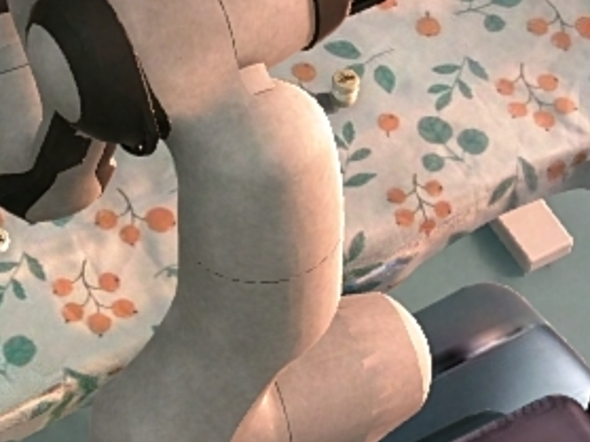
**depth of point (572, 77)
In cm, please.**
239 centimetres

**Give an estimate of the distance between point (322, 392) and point (41, 286). In cm, please.**
55 centimetres

**How far does the camera sit from point (493, 56), in cm?**
240 centimetres

**Is point (347, 246) more remote from the camera than point (322, 392)? Return a boolean.**
true

